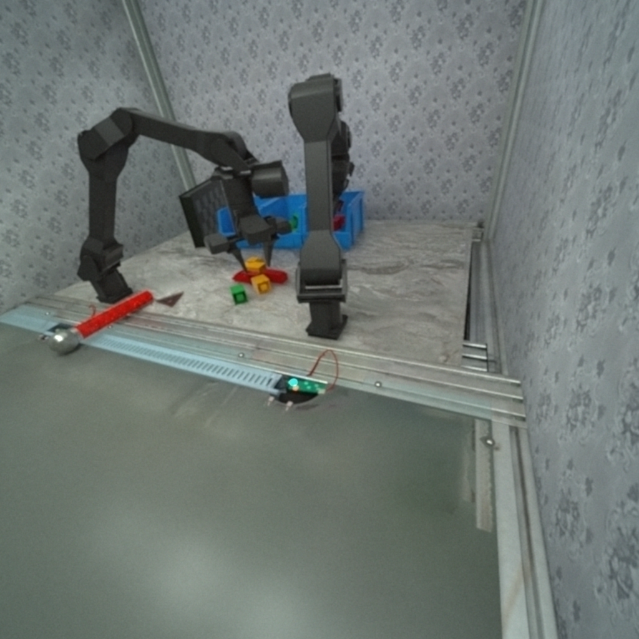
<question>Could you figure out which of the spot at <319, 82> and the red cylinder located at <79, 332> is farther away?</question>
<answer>red cylinder located at <79, 332></answer>
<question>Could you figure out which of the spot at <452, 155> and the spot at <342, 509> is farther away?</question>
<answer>spot at <452, 155></answer>
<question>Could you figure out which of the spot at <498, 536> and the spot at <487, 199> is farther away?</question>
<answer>spot at <487, 199></answer>
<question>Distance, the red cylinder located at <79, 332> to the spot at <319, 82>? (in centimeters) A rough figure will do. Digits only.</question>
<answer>65</answer>
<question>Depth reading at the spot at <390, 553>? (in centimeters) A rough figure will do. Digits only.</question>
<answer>27</answer>
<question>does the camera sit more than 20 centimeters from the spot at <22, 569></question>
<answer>yep</answer>
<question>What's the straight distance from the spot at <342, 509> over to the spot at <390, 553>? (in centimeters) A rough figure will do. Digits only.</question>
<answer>6</answer>
